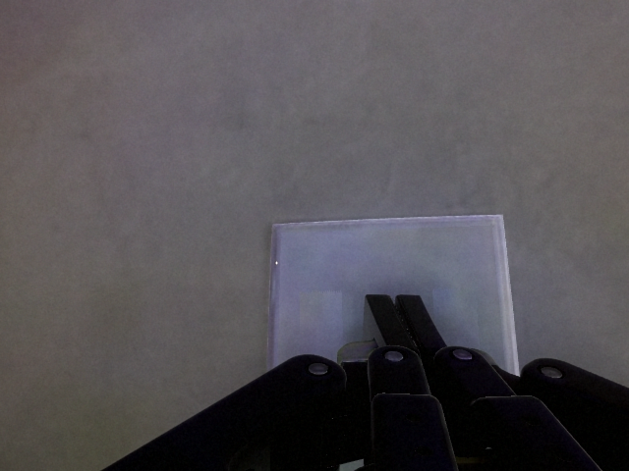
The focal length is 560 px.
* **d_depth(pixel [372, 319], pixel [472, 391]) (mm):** 41
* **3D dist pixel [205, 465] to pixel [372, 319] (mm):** 75
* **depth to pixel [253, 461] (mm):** 100
